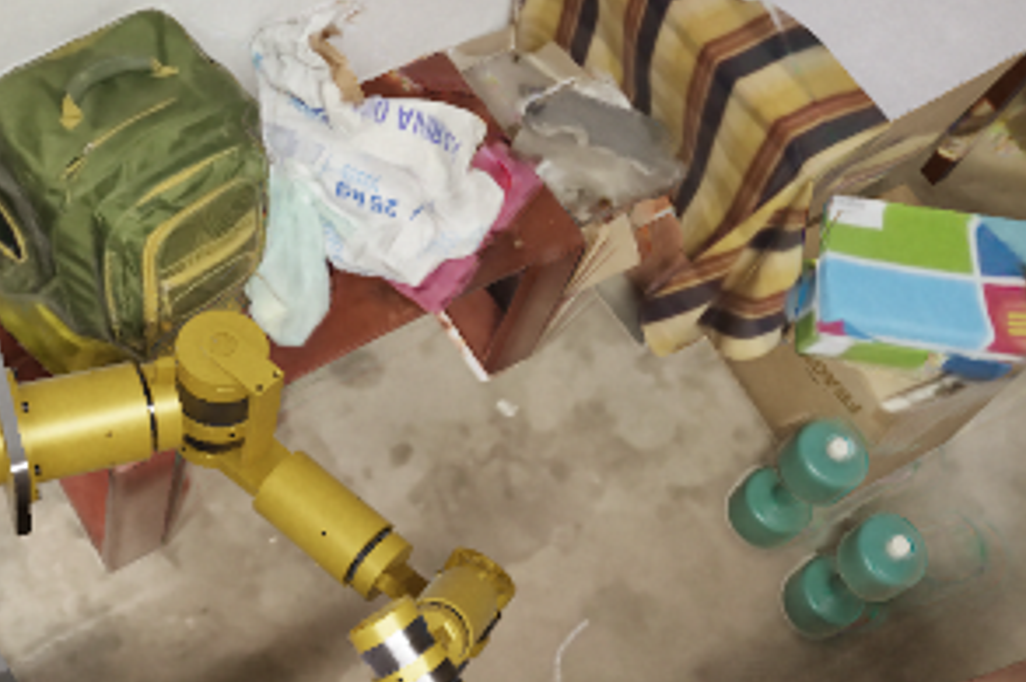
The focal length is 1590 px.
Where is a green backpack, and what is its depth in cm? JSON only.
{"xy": [159, 145], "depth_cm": 190.7}
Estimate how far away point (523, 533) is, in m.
2.635
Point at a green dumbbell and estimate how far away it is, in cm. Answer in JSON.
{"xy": [765, 515], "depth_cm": 260.6}
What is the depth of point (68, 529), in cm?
252.7
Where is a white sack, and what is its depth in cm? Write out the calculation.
Location: (369, 169)
Opposite edges: (304, 21), (448, 258)
Apparent size = √((448 - 304)² + (258 - 21)²) = 277 px
True size ≈ 38.3 cm
Depth = focal length · true size / apparent size = 1590 · 38.3 / 277 = 219.8 cm
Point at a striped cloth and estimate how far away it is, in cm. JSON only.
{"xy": [768, 155], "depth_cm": 228.8}
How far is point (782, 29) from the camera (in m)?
2.291
